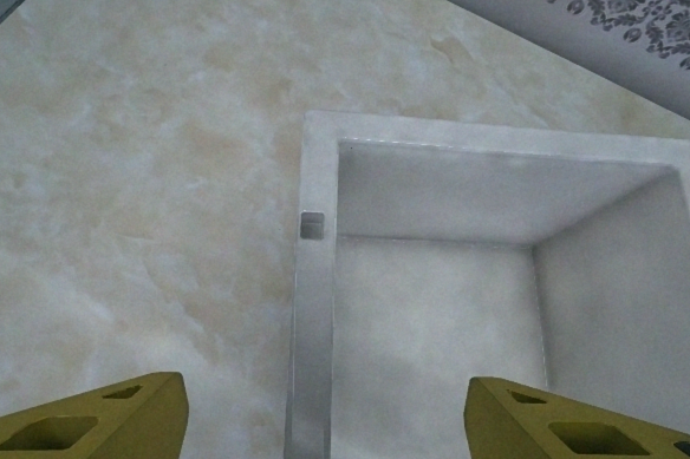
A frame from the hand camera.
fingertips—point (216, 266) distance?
~260 mm
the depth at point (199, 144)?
~367 mm
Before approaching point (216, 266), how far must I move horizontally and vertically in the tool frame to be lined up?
Left by 93 mm, then down by 93 mm
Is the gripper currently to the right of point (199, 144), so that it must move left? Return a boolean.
True
